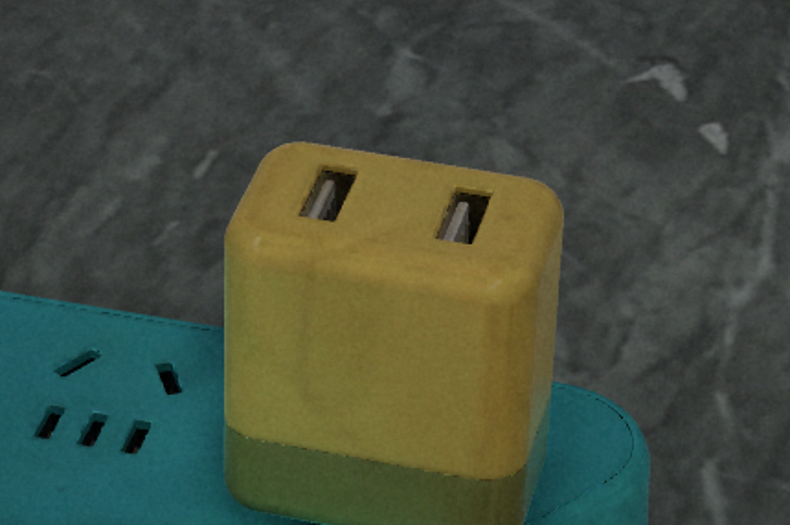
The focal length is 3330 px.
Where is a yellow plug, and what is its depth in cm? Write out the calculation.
Position in the image: (324, 413)
Opposite edges: (224, 326), (554, 350)
Apparent size = sqrt((554 - 224)**2 + (350 - 326)**2) = 331 px
Actual size ~ 4.3 cm
Distance = focal length * actual size / apparent size = 3330 * 4.3 / 331 = 43.3 cm
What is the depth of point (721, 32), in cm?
57.1
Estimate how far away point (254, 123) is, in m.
0.560
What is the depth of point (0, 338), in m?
0.482
